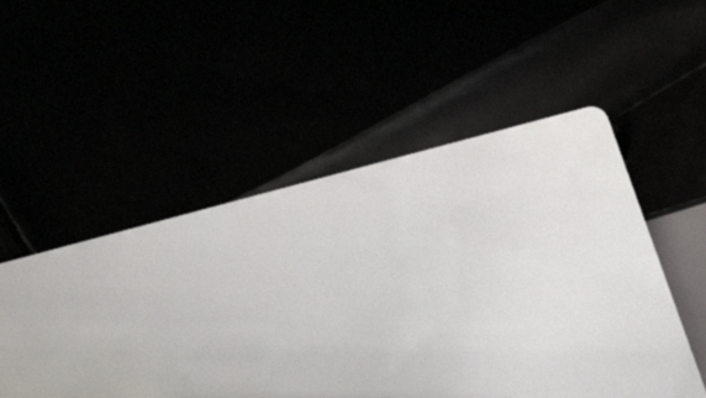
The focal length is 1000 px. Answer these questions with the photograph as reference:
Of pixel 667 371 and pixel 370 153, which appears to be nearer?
pixel 667 371

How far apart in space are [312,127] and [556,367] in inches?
13.20

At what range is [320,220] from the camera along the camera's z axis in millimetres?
174

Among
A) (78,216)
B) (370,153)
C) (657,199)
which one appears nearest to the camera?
(370,153)

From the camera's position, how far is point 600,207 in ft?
0.56

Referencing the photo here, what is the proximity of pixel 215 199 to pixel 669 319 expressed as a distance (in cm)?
34.1

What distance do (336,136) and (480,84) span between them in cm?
17.4

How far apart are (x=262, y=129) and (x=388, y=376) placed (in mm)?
336

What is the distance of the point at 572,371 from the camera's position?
0.540ft

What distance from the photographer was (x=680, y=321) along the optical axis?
0.17 m

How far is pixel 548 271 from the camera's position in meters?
0.17

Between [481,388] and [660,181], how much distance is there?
0.84 metres

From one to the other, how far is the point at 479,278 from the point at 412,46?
1.115 ft

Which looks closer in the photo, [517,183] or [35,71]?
[517,183]

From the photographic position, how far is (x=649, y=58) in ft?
1.09

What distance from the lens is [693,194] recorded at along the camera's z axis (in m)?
0.95

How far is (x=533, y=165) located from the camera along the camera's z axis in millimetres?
174

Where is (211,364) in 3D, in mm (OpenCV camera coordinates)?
(-23, 27, 168)

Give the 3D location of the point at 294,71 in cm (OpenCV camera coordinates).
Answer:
(-2.9, -6.4, 49.9)

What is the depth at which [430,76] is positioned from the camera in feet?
1.61

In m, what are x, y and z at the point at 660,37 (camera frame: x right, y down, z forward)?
(0.106, -0.056, 0.338)

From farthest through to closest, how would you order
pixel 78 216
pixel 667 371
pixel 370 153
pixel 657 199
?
pixel 657 199
pixel 78 216
pixel 370 153
pixel 667 371
